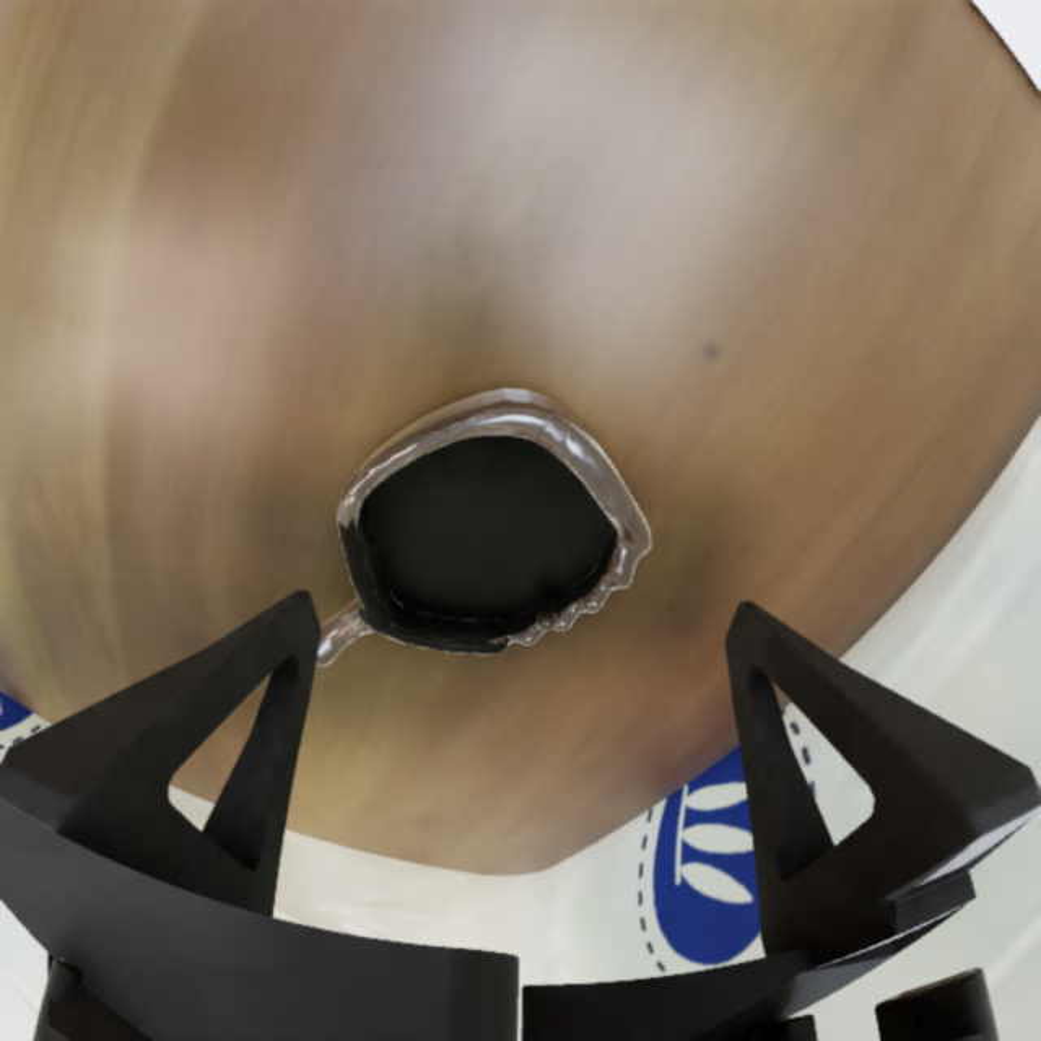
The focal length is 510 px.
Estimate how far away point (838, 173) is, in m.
0.085
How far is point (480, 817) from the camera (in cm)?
25.1
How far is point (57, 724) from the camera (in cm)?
4.7
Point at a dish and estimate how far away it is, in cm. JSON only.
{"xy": [441, 529], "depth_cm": 12.7}
